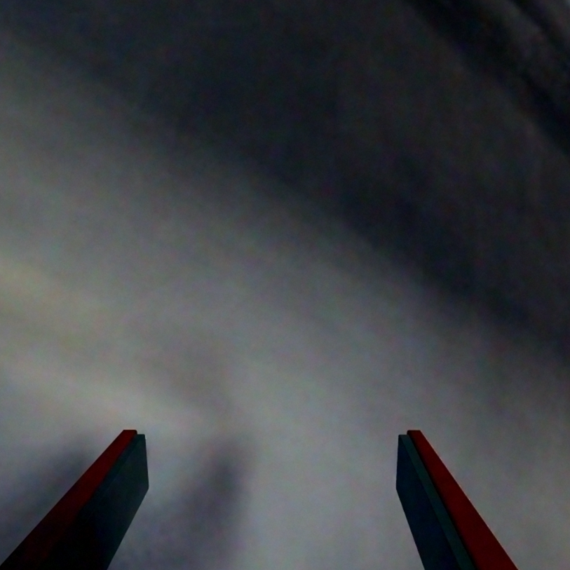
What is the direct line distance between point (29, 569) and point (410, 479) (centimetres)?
9 centimetres
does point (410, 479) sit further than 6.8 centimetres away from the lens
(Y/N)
Y
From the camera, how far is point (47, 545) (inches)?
4 inches
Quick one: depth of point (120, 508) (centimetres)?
12 centimetres
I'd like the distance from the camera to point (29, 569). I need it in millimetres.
84 millimetres
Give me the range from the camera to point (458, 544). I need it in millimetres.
89 millimetres
